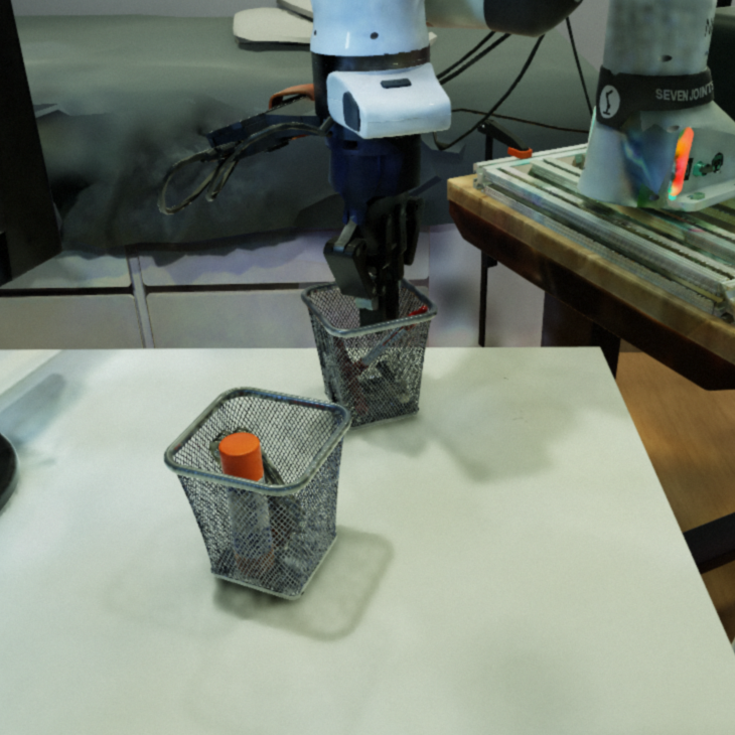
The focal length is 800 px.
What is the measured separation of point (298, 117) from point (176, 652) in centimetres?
38.8

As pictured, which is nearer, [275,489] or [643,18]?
[275,489]

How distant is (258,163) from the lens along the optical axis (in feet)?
6.38

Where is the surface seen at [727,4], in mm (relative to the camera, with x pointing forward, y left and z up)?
(1255, -567, 572)

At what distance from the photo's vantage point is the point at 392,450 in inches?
27.00

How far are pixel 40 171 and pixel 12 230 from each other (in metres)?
0.07

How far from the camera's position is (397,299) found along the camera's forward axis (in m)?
0.69

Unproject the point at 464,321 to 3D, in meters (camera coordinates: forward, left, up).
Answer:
(2.179, -0.265, 0.125)

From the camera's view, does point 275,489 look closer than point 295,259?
Yes

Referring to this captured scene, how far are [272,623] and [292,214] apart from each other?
1.59 m

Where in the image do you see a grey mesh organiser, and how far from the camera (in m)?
(378, 411), 0.708 m

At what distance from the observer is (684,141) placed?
2.828 feet

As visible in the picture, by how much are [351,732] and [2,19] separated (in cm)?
63.8

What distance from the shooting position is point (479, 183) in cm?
114.9

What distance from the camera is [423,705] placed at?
468 millimetres

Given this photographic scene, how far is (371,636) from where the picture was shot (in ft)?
1.68

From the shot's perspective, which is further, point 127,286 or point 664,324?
point 127,286

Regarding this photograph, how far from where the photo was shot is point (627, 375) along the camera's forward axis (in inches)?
86.43
